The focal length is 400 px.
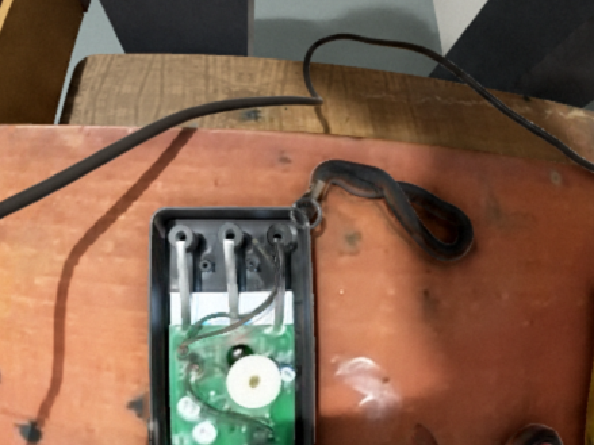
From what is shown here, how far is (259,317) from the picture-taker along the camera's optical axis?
6.55 inches

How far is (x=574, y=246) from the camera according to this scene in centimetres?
20.1

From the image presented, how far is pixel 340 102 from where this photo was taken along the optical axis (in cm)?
35.5

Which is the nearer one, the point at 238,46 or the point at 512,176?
the point at 512,176

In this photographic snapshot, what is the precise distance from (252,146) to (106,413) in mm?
144

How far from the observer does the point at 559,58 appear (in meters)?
0.357

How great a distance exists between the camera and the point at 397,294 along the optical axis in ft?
0.602

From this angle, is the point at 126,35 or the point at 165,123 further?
the point at 126,35

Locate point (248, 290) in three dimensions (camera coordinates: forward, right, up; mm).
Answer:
(173, -21, -30)

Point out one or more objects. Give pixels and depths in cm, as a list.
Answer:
- power cord [45,187]: 12.2 cm

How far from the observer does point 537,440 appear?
16.1 cm

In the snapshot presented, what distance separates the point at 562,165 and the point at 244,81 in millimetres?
269

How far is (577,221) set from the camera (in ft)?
0.668

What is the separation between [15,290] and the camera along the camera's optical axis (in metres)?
0.160

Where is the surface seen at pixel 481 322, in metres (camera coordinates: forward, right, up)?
(0.186, 0.094, -0.051)

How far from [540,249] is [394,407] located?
0.379 ft

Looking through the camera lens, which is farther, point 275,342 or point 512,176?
point 512,176

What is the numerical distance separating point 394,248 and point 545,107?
0.346m
